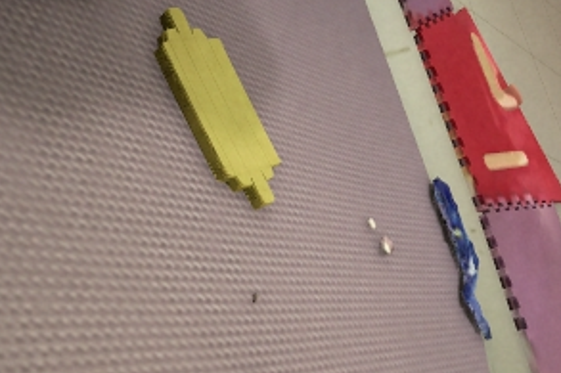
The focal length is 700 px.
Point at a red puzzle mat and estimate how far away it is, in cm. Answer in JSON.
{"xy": [498, 127], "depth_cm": 106.5}
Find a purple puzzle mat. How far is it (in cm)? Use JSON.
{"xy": [538, 318], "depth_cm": 90.6}
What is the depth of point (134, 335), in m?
0.44
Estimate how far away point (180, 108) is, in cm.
55.3
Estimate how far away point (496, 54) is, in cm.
123.1
